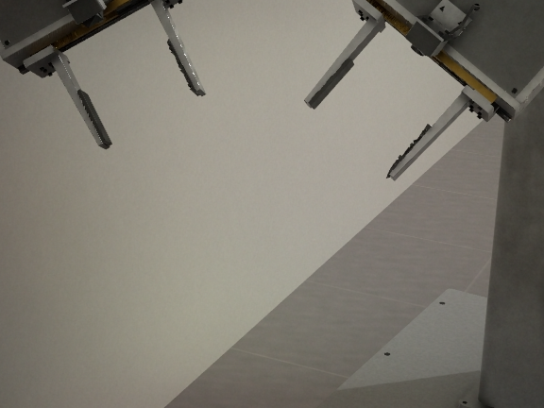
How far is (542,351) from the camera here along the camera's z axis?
4.704 feet

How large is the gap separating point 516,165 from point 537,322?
0.678 ft

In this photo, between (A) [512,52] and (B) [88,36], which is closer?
(A) [512,52]

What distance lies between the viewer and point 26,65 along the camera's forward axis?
0.90 metres

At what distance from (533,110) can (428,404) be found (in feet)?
1.43

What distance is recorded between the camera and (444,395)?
1549mm

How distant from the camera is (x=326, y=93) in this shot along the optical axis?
34.55 inches

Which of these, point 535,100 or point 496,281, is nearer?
point 535,100

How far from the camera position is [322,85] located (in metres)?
0.87

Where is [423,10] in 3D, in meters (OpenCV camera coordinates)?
(0.114, -0.145, 0.849)

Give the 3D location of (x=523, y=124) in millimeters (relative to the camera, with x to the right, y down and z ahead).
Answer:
(303, -96, 1355)

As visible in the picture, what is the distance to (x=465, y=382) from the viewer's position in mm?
1583

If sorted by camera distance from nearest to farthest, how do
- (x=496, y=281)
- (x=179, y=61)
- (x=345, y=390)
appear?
(x=179, y=61) → (x=496, y=281) → (x=345, y=390)

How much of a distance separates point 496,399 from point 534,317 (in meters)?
0.14

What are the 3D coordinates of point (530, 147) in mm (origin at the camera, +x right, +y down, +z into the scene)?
(312, -68, 1359)

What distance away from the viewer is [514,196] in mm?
1390

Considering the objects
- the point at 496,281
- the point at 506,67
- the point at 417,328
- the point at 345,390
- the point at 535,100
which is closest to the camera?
the point at 506,67

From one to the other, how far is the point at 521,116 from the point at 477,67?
1.761 ft

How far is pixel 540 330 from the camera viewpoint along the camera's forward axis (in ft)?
4.68

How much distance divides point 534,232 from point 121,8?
2.226ft

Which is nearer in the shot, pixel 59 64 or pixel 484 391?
pixel 59 64

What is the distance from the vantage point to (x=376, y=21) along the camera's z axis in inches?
34.01

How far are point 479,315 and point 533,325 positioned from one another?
347 mm
